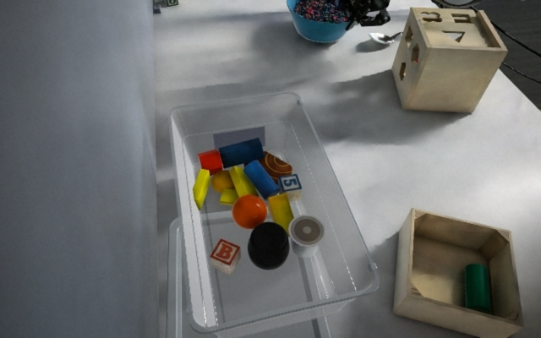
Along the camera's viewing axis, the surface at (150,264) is 19.0 in out.
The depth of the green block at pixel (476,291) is 19.3 in.
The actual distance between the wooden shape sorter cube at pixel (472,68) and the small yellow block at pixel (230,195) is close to 19.2 in.
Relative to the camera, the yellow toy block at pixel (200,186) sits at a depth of 22.4 in.
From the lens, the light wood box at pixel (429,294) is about 20.2 in away.
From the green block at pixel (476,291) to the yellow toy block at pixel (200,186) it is 15.7 in.
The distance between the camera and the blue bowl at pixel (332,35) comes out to 34.2 in.
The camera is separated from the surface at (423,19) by 29.6 in.
